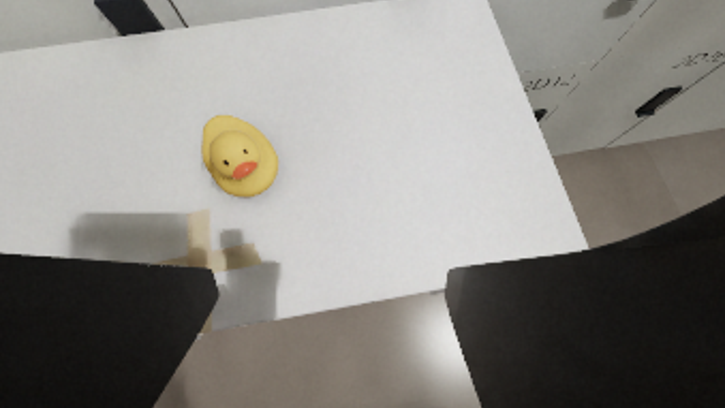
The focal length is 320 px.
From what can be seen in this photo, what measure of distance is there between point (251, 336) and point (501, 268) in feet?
3.63

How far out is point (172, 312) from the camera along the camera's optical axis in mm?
82

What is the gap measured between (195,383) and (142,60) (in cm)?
94.3

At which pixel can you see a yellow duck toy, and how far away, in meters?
[242, 150], 0.304 meters

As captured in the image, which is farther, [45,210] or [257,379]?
[257,379]

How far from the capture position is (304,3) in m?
0.45

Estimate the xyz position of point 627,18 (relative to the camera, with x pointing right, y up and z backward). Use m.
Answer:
(0.484, 0.339, -0.573)

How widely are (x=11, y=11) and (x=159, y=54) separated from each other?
0.545 ft

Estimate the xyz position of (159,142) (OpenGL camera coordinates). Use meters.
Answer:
(-0.238, 0.073, -0.383)

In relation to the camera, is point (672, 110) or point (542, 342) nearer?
point (542, 342)

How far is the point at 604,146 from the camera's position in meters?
1.17

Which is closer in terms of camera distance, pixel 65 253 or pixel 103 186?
pixel 65 253

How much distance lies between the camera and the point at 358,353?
3.269 feet

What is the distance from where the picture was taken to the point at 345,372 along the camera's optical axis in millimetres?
980

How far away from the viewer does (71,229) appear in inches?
13.80

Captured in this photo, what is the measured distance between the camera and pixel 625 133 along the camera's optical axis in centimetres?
107.8

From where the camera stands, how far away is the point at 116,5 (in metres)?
0.40

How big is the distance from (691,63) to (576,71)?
0.32 meters
